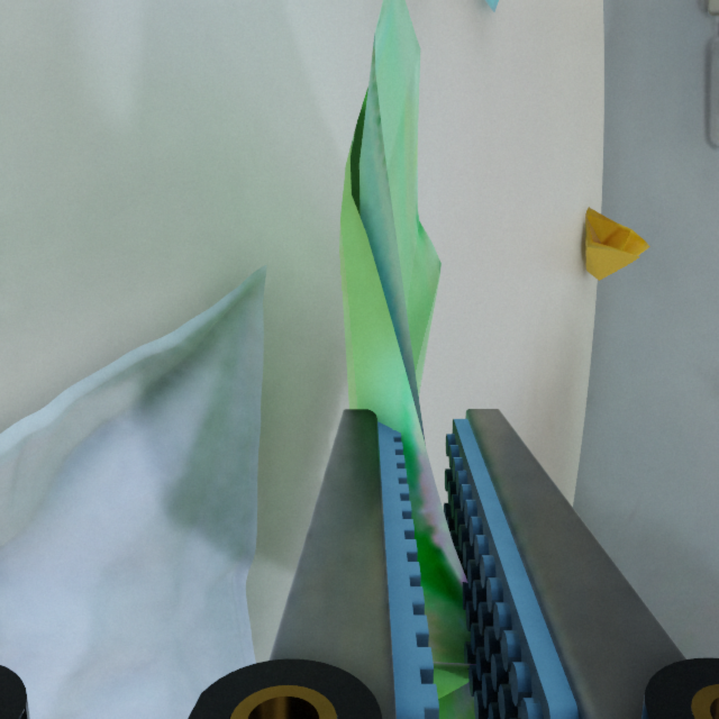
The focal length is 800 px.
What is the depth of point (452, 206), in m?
0.36
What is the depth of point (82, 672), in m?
0.15
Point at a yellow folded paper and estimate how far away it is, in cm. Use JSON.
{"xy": [620, 247], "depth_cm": 70.2}
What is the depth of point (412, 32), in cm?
15.6
